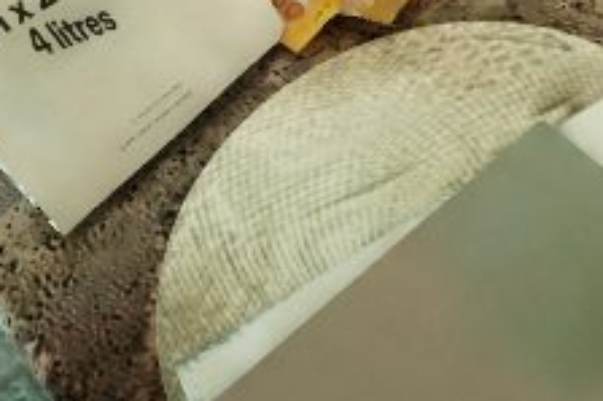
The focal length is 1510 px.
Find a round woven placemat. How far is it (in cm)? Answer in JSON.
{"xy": [243, 219], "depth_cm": 104.5}
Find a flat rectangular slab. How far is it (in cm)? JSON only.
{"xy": [553, 254], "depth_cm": 93.3}
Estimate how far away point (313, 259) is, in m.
1.005
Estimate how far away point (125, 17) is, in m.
1.052
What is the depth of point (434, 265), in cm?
95.5
